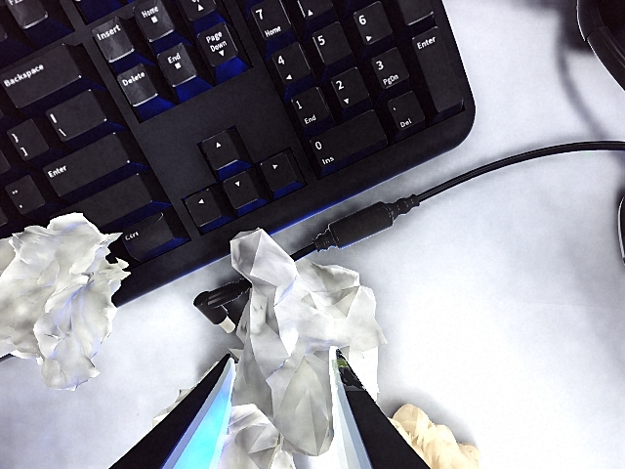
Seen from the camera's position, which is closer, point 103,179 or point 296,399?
point 296,399

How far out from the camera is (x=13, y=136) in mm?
103

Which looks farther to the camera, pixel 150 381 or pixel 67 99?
pixel 150 381

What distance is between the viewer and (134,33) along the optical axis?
102 mm

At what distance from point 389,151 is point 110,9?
135 mm

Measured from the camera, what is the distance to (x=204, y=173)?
4.46 inches

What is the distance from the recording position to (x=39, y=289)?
0.089 m

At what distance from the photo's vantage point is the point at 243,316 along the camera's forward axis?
118 millimetres

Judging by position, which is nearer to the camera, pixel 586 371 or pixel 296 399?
pixel 296 399

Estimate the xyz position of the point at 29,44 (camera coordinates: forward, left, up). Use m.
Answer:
(0.103, 0.121, 0.081)

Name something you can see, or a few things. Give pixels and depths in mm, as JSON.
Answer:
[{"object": "white paper ball", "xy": [298, 303], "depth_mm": 94}]

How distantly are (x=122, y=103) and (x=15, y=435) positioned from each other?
0.645 ft

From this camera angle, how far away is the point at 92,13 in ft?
0.332

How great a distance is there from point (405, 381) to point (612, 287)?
0.122 meters

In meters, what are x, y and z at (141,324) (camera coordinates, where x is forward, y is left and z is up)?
(0.137, 0.097, -0.051)

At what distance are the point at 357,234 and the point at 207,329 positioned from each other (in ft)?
0.326

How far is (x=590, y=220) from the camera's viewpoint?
0.427 feet

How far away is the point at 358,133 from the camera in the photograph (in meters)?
0.107
